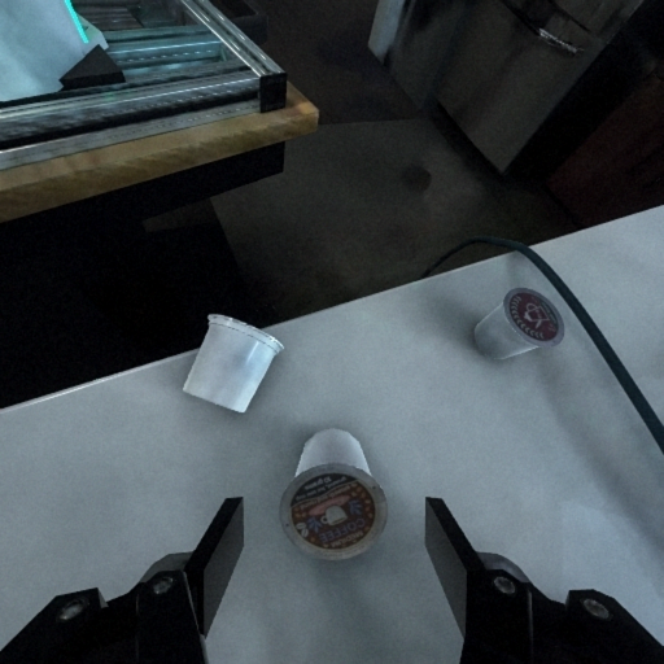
**How far am I from the spot at [170, 100], measured at the fingertips?**
15.2 inches

**Per the end effector's camera, does it need to go up or down to point at the spot at [94, 392]?**
Up

**Measure the sideways offset of the spot at [94, 392] from the jaws.**
Left: 5.7 inches

**How far are you from the spot at [187, 454]? Measure from the fingertips.**
3.8 inches

**What's the forward offset of the spot at [94, 392] from the fingertips along the tool axis?**
1.9 inches

